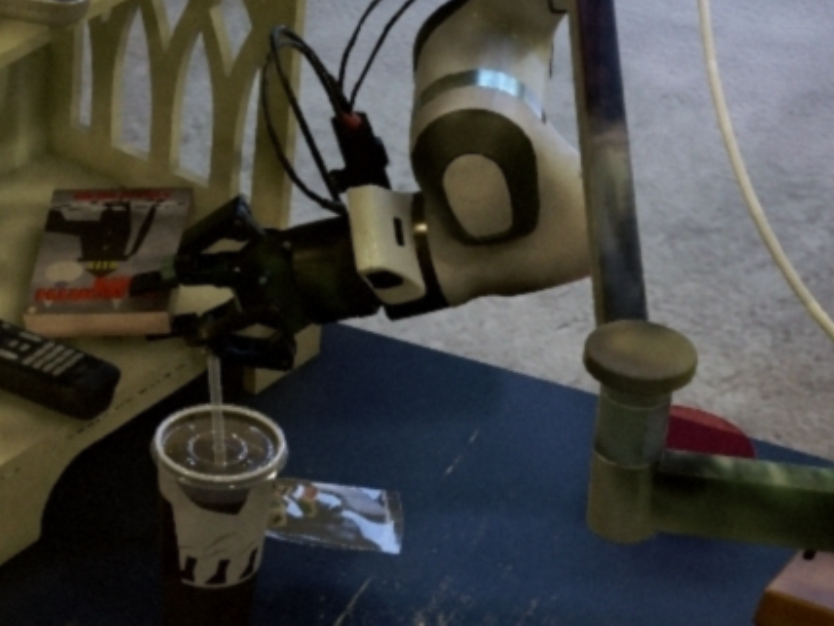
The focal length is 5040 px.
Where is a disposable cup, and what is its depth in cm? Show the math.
Location: (209, 521)
Endpoints: (160, 547), (262, 547)
Size in pixels = 262 - 160 = 102 px
Actual size ~ 7.1 cm
Distance from the camera = focal length * actual size / size in pixels = 5040 * 7.1 / 102 = 350.8 cm
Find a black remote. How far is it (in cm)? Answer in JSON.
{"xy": [22, 355], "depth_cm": 360.0}
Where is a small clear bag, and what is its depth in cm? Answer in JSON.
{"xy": [301, 502], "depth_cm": 364.2}
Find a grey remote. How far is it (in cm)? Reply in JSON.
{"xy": [32, 0], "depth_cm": 341.9}
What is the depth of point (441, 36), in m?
3.593
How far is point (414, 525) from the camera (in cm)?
365.9
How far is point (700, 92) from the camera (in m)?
5.039
